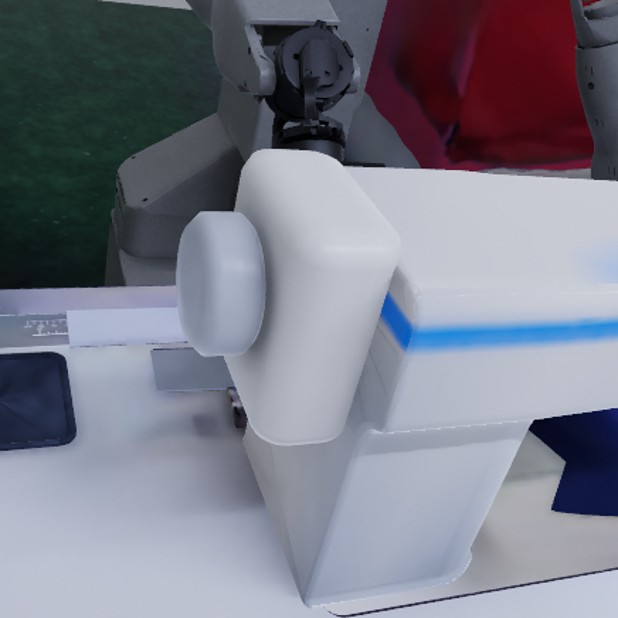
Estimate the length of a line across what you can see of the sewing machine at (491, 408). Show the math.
Physical size ≈ 26.2 cm
Edges: (491, 174), (491, 592)
Size in the image = 592 - 174 = 418 px
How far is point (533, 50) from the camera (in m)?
2.10
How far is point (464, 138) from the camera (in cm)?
218.9
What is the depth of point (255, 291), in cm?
36.9
